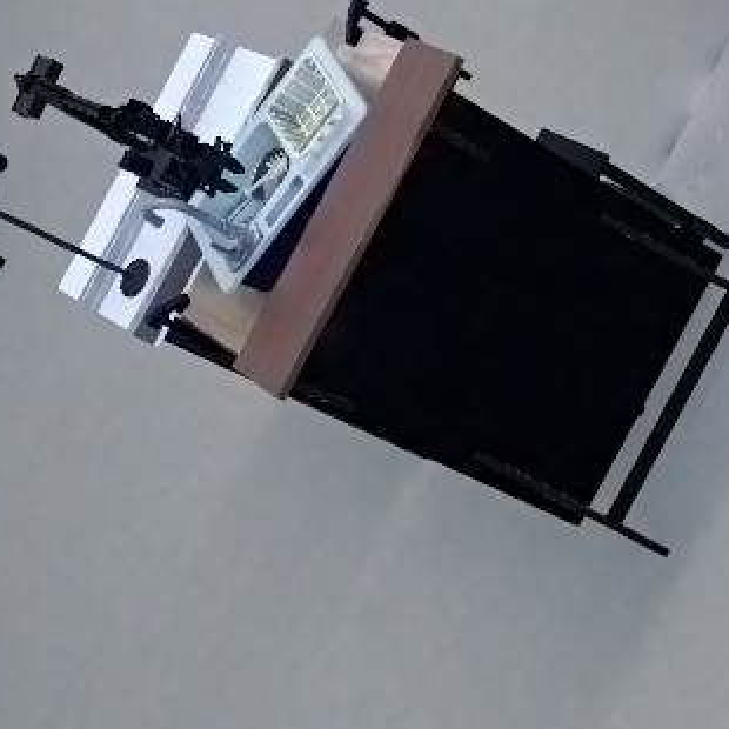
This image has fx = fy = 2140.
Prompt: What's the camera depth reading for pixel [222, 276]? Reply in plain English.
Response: 11.7 ft.

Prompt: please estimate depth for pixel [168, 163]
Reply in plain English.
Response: Its depth is about 12.4 ft.

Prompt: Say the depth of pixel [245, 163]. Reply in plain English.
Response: Looks like 12.1 ft.

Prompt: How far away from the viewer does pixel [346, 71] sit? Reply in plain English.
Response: Roughly 11.6 ft.

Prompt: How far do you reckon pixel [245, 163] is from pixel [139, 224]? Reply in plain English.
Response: About 1.3 ft apart.

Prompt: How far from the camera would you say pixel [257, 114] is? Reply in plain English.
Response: That's 12.0 ft.

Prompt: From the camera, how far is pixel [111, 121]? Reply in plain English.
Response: Roughly 11.5 ft.

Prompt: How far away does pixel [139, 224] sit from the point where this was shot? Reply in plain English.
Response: The depth is 13.2 ft.

